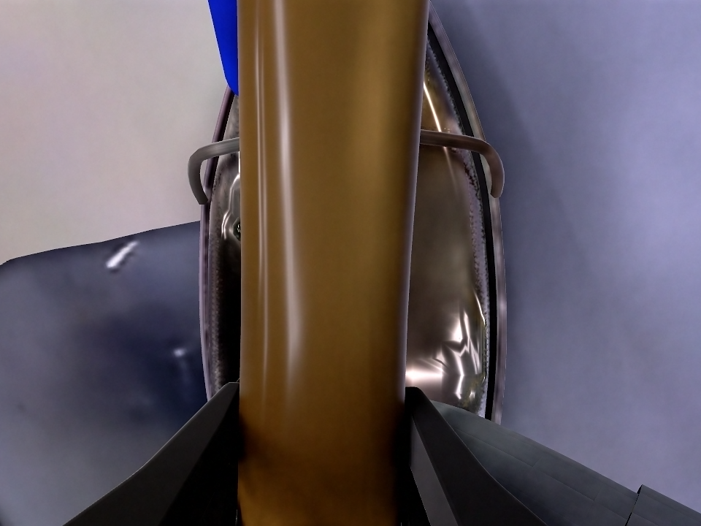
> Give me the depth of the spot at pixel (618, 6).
207mm
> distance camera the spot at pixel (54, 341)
259mm
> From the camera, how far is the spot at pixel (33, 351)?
262mm
